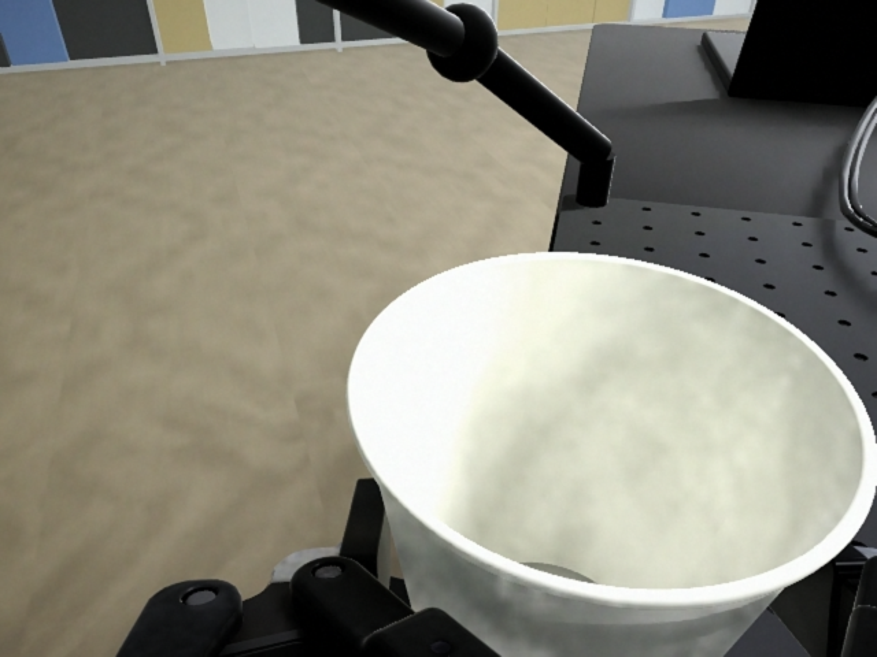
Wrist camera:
Per the wrist feed, pointing the jaws at the point at column 461, row 416 needs a move up.
Along its own axes, the gripper should go toward the point at column 622, row 440 by 2.0 centimetres right and 1.0 centimetres up.
The side-to-side move that centers the gripper on the point at column 461, row 416 is 2.3 centimetres left.
Relative to my fingers, the point at column 574, row 140 is on my right.
The forward offset of the point at column 574, row 140 from the gripper's fingertips along the gripper's pointing direction is 26.0 centimetres.
Looking down the gripper's axis, the fingertips are behind the point at column 461, row 416 by 0.9 centimetres.
